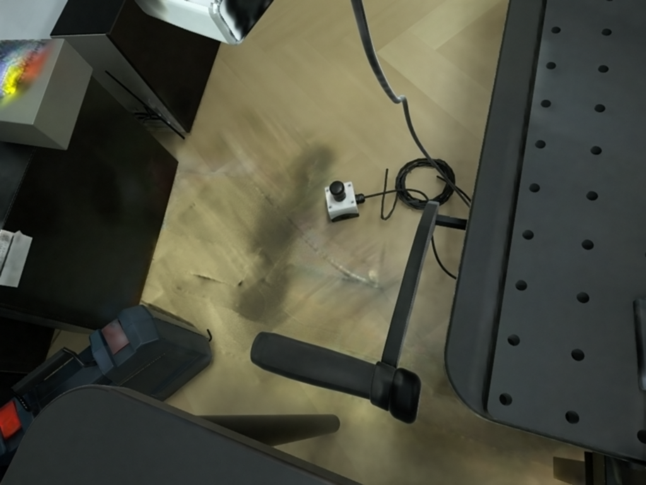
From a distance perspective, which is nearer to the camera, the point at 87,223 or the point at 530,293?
the point at 530,293

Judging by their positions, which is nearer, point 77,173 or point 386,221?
point 77,173

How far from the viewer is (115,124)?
101.9 centimetres

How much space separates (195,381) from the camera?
40.26 inches

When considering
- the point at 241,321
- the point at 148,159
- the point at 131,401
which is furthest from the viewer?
the point at 148,159

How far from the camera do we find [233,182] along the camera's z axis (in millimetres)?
1210

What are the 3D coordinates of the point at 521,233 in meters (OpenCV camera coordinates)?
(0.112, -0.005, 0.241)

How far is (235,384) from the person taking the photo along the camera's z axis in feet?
3.278

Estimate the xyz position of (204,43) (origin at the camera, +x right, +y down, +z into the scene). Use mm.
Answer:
(-369, -617, 1328)

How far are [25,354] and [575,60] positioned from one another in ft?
4.137

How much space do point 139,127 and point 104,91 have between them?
134 mm

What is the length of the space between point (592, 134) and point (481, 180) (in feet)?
0.219

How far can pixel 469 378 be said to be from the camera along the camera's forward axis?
234 mm

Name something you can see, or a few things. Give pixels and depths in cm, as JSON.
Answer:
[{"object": "black handle", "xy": [387, 378], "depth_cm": 22.2}]

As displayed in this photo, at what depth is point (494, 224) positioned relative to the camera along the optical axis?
10.30 inches

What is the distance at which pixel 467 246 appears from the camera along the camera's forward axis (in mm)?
260

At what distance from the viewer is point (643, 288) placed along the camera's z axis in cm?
21.9

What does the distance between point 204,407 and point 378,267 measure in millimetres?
522
